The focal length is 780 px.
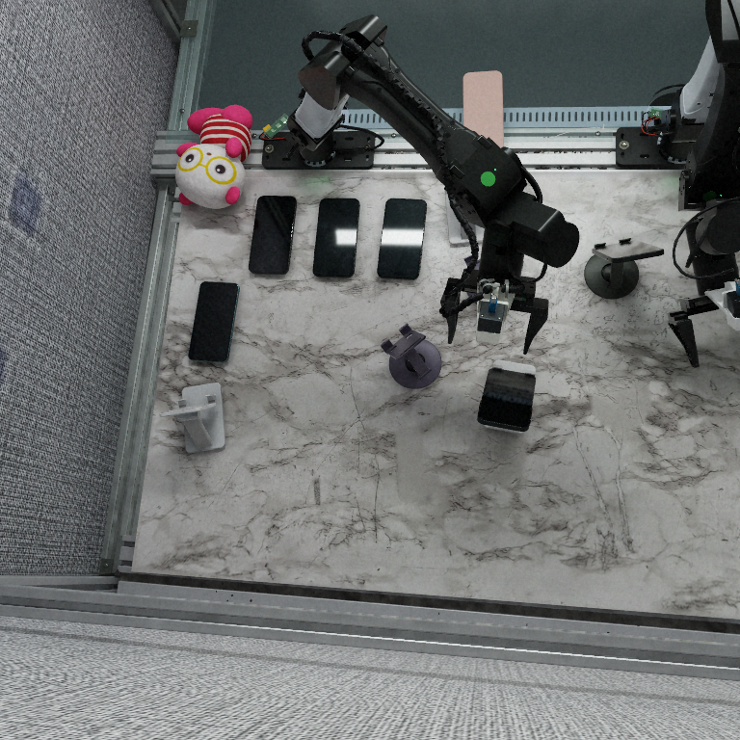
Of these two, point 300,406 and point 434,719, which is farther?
point 300,406

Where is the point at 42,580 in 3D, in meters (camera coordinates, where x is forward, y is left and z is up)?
(1.058, 0.441, -0.284)

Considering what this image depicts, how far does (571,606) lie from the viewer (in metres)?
1.157

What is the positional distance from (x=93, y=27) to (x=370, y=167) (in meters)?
0.491

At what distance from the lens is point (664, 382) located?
1.210 metres

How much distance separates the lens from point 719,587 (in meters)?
1.125

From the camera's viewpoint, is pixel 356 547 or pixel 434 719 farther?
pixel 356 547

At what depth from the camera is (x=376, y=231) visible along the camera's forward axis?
1343 mm

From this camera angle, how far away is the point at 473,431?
1231 mm

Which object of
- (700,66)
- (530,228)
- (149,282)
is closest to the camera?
(530,228)

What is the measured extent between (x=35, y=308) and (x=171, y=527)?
15.94 inches

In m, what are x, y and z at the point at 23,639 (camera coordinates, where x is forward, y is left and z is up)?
(0.706, 0.311, -0.242)

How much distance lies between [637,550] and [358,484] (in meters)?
0.427

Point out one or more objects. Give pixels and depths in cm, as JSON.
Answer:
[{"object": "plush toy", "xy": [217, 182], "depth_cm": 131.9}, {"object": "black phone", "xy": [496, 400], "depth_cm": 110.9}, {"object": "white phone stand", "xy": [194, 413], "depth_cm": 121.5}, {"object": "purple round phone stand", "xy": [423, 356], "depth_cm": 126.6}]

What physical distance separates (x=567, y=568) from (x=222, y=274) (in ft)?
2.437

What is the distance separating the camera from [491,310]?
0.971 metres

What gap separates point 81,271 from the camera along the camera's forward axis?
121.5 cm

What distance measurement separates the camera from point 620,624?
114.1cm
